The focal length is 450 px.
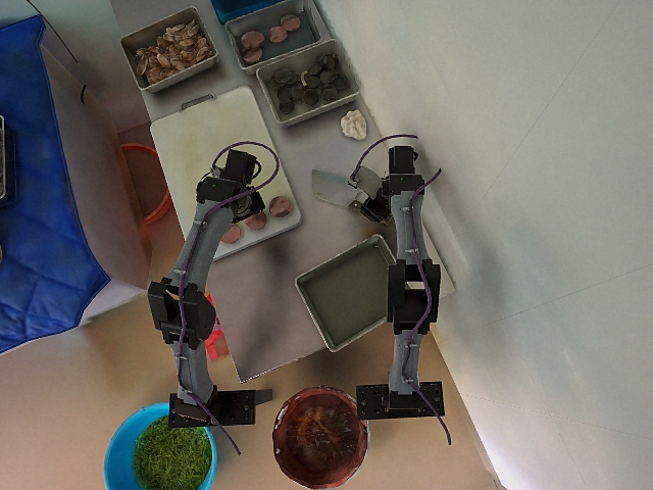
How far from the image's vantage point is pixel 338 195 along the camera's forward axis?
1255 millimetres

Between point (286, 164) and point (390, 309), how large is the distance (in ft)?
2.094

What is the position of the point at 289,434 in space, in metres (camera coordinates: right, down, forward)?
(-0.128, 0.654, 1.580)

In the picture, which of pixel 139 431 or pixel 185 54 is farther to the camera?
pixel 139 431

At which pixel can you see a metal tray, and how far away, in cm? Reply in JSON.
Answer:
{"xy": [343, 312], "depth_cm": 117.0}

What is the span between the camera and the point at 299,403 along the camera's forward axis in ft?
5.263

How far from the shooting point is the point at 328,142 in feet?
4.280

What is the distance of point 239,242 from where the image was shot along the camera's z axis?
1.221m

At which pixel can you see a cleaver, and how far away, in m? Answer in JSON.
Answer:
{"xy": [333, 184], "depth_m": 1.265}

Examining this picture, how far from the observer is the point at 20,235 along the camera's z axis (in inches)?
50.44

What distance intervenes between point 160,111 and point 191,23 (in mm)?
290

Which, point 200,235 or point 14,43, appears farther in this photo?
point 14,43

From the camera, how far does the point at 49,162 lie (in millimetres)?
1334

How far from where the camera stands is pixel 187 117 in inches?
52.52

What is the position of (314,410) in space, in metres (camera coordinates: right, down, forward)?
(-0.040, 0.580, 1.596)

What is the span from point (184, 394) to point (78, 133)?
104.3 centimetres

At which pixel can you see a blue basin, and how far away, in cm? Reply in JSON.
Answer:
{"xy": [120, 441], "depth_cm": 164.9}

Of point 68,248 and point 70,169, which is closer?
point 68,248

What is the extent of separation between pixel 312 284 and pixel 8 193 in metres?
0.860

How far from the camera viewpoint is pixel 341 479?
1.429 meters

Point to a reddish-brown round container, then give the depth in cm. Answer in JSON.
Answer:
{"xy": [331, 423], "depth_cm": 157.4}
